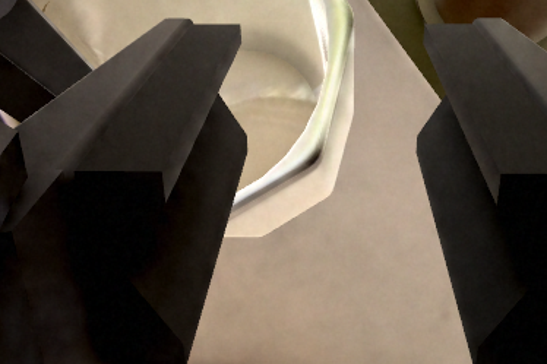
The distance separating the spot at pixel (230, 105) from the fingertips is 4.9 inches.
